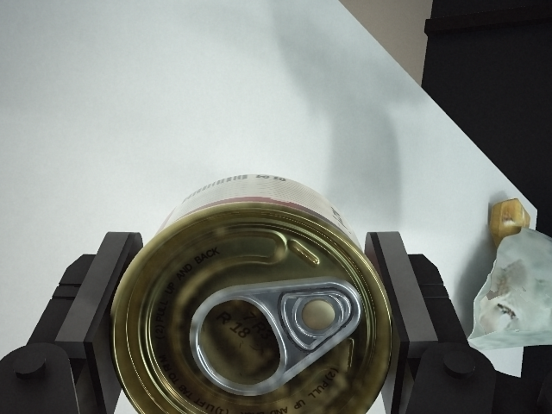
**Question:** Determine whether the spot at pixel (15, 82) or the spot at pixel (304, 79) is closer to the camera. Answer in JSON.
**Answer:** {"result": "spot at pixel (15, 82)"}

**Question:** Between the spot at pixel (515, 368) and the spot at pixel (341, 65), what's the distance? In millimeters, please. Answer in JSON.
**Answer:** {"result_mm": 739}

**Question:** Along the viewing direction, how far away is the spot at pixel (515, 368)? In millimeters, please. Answer in JSON.
**Answer:** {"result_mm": 1048}

**Question:** Work out whether the spot at pixel (40, 172) or the spot at pixel (341, 65) is the more distant one. Answer in JSON.
**Answer:** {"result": "spot at pixel (341, 65)"}

**Question:** What is the depth value of the spot at pixel (121, 159)? In millimeters, please. Answer in JSON.
**Answer:** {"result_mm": 330}

**Question:** Estimate the distance between the camera and the spot at pixel (334, 180). In millimeters, please. Answer in JSON.
**Answer:** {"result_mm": 517}

**Question:** Kindly provide the distance between the spot at pixel (40, 172) and the spot at pixel (15, 82). In millimeters, please. Answer in JSON.
**Answer:** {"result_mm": 41}

